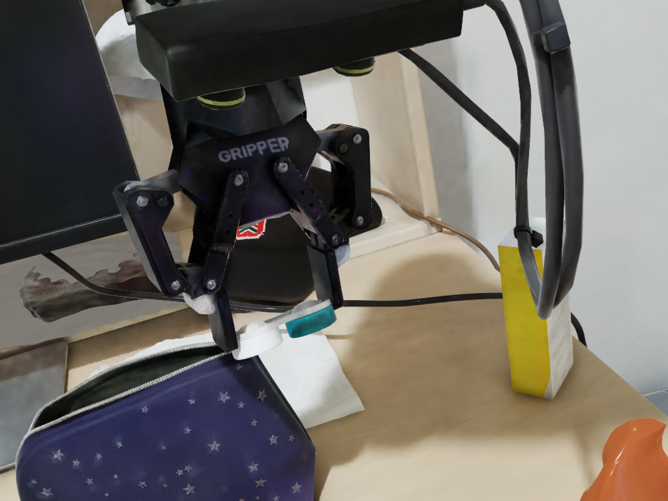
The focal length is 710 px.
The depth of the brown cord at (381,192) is 958 mm.
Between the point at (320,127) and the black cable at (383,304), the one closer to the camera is the black cable at (383,304).
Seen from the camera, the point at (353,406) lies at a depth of 585 mm.
